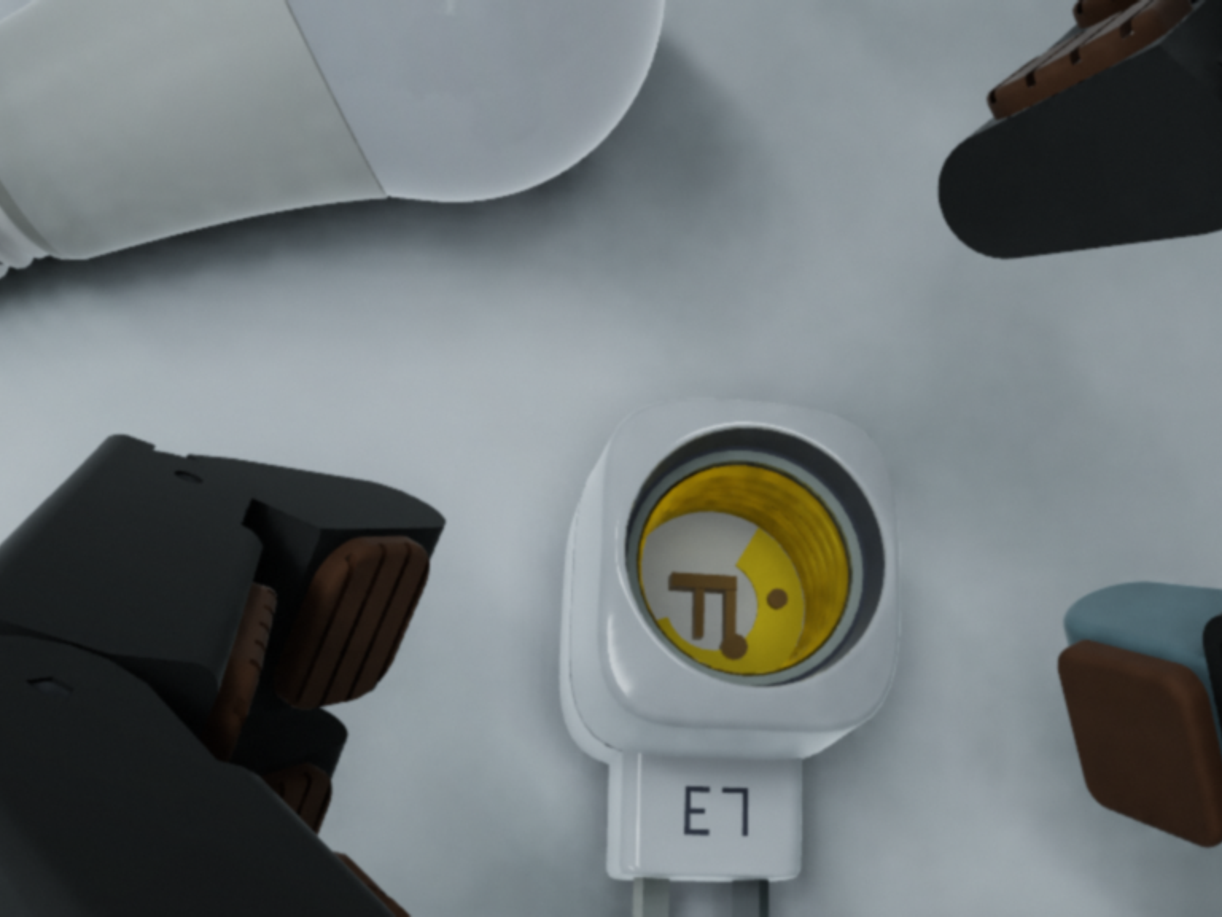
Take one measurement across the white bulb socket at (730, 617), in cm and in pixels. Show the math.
Physical span ≈ 6.1 cm
Edges: (730, 399), (730, 881)
Span in pixels = 881 − 399 = 482 px
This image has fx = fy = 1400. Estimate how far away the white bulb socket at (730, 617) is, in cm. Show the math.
Depth = focal length × physical span / span in pixels = 1400 × 6.1 / 482 = 17.7 cm
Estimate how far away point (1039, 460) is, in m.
0.23
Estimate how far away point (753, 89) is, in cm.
23.8
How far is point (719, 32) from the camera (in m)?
0.24
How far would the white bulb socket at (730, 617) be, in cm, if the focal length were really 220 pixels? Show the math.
Depth = focal length × physical span / span in pixels = 220 × 6.1 / 482 = 2.8 cm
